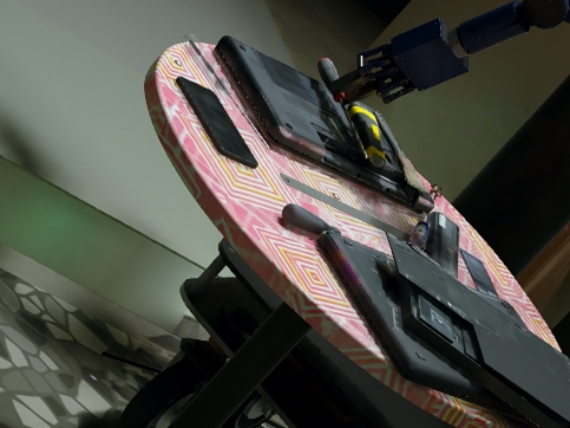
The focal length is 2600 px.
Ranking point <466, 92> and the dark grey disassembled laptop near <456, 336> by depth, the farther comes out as point <466, 92>.
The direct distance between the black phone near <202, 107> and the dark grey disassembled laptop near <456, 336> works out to 0.46 metres.
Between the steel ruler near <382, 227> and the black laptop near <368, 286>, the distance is 0.31 metres.
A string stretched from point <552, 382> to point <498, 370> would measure 0.14 metres.
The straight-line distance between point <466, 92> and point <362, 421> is 1.39 metres.
